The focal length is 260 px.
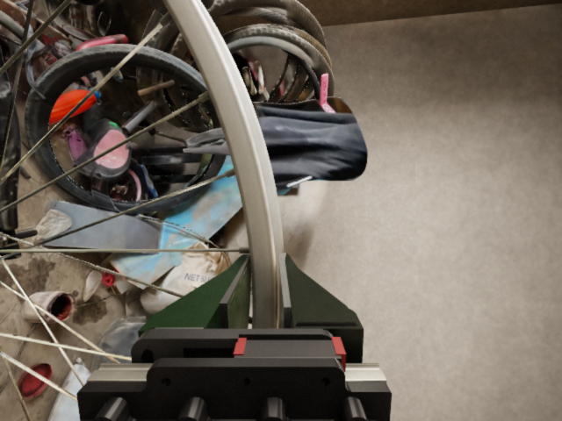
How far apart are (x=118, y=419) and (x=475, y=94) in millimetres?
1857

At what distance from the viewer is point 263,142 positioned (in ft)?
0.533

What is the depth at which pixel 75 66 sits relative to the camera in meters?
0.756

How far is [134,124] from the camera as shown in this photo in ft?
2.954

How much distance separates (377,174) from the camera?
146.6 centimetres

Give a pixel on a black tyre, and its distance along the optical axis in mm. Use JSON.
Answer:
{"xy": [33, 111], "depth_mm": 787}

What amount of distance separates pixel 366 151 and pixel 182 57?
28.39 inches

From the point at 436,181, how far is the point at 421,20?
0.888m

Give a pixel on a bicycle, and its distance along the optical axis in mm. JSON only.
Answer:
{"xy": [265, 223], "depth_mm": 139}

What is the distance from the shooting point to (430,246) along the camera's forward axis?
4.704 feet

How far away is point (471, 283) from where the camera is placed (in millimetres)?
1411

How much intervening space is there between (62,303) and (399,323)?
153.4 centimetres

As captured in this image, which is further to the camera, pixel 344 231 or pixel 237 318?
pixel 344 231

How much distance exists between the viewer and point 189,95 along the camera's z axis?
3.399 ft

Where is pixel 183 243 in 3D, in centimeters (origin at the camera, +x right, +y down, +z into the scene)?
(-45.2, 15.2, 122.3)

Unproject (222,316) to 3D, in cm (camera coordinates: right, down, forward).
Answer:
(-2.2, 4.0, 9.9)

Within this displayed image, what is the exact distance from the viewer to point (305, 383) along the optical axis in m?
0.067

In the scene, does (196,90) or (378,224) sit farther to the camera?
(378,224)

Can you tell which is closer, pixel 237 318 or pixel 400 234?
pixel 237 318
